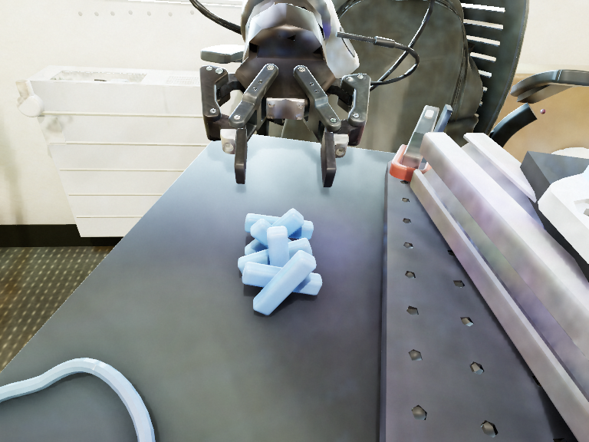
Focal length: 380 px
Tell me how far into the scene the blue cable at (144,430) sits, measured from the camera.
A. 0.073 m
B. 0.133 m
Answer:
B
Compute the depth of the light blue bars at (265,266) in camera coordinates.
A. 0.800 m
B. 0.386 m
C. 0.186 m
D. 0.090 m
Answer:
C
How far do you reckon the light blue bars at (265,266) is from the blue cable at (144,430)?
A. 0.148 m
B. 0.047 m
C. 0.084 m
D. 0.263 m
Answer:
C
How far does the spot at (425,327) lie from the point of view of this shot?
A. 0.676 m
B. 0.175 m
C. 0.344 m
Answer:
B
